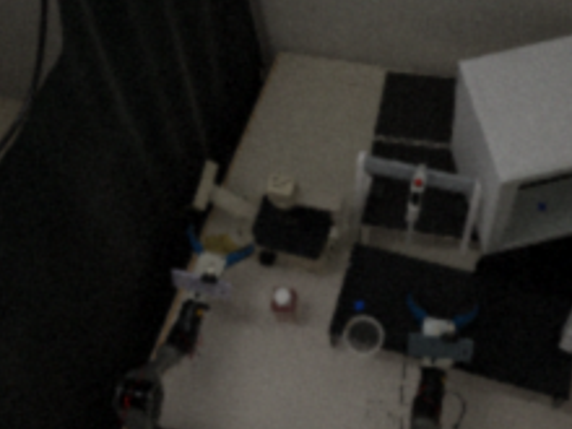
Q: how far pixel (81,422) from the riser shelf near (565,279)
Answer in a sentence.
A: Taking depth into account, pixel (81,422) and the riser shelf near (565,279) are 4.2 ft apart.
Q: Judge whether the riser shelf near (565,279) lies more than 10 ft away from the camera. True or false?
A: false
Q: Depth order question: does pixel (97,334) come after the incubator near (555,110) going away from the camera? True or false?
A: true
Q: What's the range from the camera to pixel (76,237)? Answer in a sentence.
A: From where the picture was taken, pixel (76,237) is about 6.6 ft away.
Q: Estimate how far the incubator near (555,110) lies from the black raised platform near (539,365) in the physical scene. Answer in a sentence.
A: The 3D distance between the black raised platform near (539,365) and the incubator near (555,110) comes to 2.0 ft.
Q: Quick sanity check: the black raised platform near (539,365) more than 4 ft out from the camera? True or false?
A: true
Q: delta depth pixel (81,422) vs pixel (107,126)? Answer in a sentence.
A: Pixel (81,422) sits deeper in the scene than pixel (107,126), by 1.4 ft.
